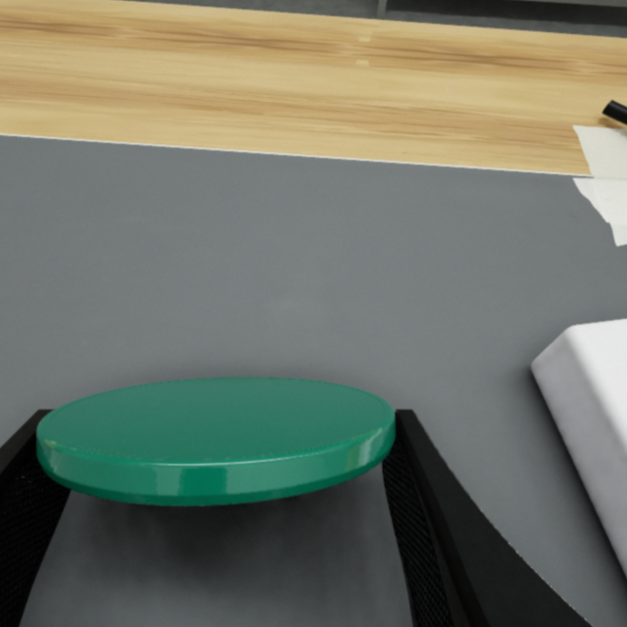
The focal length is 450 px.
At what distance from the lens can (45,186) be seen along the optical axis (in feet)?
0.690

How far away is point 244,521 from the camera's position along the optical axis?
0.138 metres

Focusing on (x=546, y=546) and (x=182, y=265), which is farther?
(x=182, y=265)

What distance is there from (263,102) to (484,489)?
8.65 inches

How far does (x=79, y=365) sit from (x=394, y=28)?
0.283 metres

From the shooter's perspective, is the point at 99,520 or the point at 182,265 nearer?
the point at 99,520

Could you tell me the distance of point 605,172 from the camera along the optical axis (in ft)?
0.769

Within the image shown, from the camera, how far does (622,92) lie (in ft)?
0.895

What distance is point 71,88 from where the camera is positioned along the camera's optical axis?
0.254m

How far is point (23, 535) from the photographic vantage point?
0.327 feet

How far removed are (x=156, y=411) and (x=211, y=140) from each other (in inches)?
6.72

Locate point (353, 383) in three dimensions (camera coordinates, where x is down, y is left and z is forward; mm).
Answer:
(26, -14, 165)

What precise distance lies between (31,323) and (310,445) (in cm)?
14.2

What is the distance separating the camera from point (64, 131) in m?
0.233

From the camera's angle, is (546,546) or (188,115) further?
(188,115)

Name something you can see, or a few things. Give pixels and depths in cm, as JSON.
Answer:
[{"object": "green lid", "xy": [126, 456], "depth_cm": 7.6}]

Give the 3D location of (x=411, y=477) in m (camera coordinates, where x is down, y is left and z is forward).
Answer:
(0.037, -0.021, 0.102)

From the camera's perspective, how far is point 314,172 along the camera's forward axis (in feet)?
0.736
